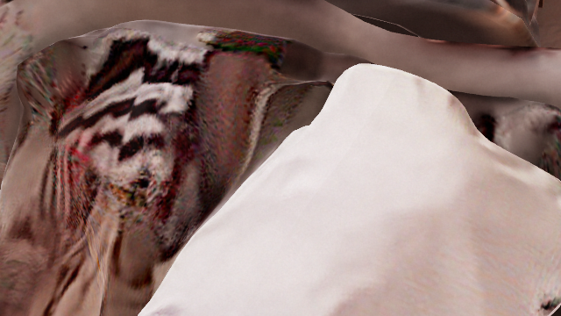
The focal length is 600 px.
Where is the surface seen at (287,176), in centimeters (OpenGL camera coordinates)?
(0.4, -1.1, -35.1)

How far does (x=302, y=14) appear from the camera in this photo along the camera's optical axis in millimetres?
464

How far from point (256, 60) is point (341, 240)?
0.605 ft

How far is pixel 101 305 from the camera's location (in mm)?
464

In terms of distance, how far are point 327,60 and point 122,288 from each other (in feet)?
0.772

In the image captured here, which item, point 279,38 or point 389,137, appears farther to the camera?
point 279,38

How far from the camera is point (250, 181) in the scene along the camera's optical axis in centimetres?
38.7

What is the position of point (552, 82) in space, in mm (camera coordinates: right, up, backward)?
(181, 50, -400)

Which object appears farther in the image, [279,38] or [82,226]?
[82,226]

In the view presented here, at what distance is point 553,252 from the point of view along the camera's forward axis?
324mm

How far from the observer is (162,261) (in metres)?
0.479

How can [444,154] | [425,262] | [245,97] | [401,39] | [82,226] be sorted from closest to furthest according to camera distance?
[425,262], [444,154], [401,39], [245,97], [82,226]

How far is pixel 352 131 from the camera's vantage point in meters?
0.356

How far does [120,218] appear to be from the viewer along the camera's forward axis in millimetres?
483

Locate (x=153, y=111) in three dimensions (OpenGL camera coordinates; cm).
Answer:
(-9.6, 3.6, -45.9)

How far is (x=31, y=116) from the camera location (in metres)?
0.552

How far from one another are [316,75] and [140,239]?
189 millimetres

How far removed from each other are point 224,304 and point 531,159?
0.227 m

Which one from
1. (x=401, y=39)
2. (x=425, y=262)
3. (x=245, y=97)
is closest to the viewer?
(x=425, y=262)

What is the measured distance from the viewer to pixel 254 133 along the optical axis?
0.461 meters

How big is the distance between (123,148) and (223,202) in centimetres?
9.2

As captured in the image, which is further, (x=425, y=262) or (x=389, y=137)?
(x=389, y=137)

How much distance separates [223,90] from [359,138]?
5.93 inches
